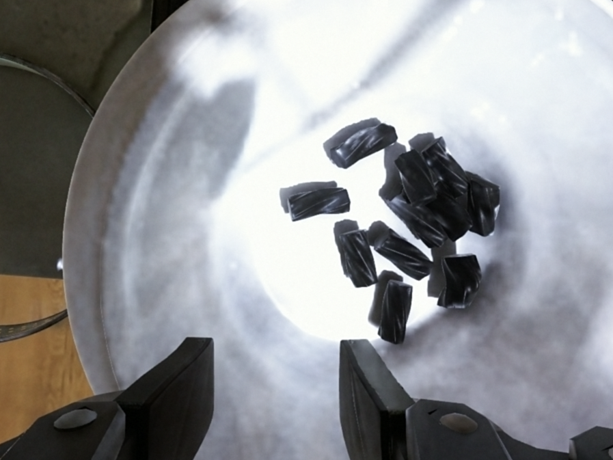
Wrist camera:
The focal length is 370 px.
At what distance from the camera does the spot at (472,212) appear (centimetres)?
Approximately 26.5 cm.
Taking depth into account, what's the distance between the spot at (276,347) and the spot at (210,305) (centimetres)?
Approximately 7.1 cm.
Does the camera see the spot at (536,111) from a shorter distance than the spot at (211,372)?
Nope.
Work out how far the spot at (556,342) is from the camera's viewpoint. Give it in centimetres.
Approximately 22.8 cm.
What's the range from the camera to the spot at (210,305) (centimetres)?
Approximately 21.6 cm.
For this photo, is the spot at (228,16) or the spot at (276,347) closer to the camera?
The spot at (228,16).
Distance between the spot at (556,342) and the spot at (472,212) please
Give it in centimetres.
Approximately 9.4 cm.
